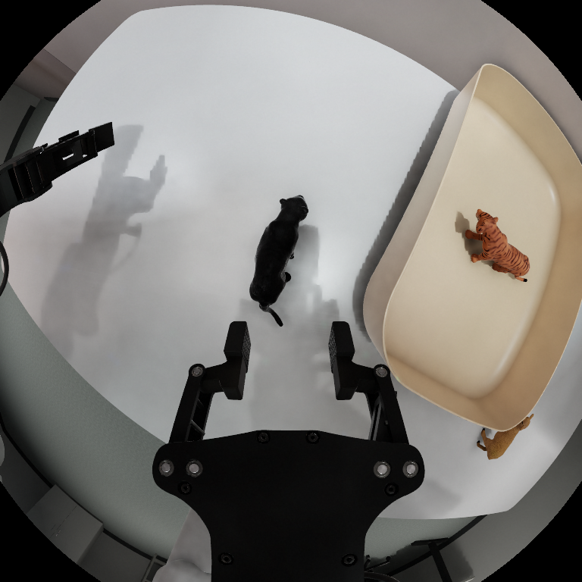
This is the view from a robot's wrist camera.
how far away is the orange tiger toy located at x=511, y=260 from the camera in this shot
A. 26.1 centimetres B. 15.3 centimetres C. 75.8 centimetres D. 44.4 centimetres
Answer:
B.
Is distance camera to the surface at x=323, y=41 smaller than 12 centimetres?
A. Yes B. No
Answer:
B.
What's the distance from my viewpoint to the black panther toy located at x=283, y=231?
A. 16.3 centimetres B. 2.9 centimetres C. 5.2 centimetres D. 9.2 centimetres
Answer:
A.
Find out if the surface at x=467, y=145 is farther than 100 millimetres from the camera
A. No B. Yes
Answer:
B.
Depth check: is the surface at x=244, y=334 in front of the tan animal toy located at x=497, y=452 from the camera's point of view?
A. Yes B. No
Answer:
A.
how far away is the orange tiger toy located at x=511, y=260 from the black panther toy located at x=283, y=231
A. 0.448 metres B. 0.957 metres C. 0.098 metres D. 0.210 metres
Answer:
D.
